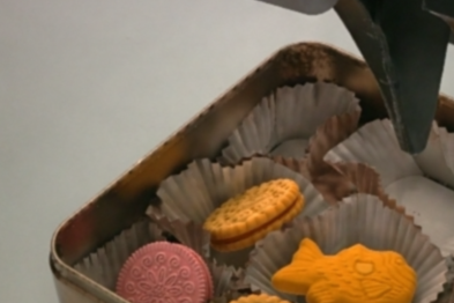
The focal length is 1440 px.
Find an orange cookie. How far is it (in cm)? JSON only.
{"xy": [247, 209], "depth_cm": 66.0}
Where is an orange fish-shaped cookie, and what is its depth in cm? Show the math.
Position in the image: (322, 279)
Edges: (277, 272), (415, 288)
Size in the image = sqrt((415 - 277)^2 + (288 - 272)^2) = 139 px
Actual size ≈ 6.2 cm
Depth = focal length * actual size / size in the image = 1440 * 6.2 / 139 = 64.2 cm
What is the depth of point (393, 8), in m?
0.476
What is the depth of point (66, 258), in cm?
62.8
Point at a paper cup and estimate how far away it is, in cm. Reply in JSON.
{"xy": [327, 108], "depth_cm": 72.4}
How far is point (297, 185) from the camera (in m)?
0.669
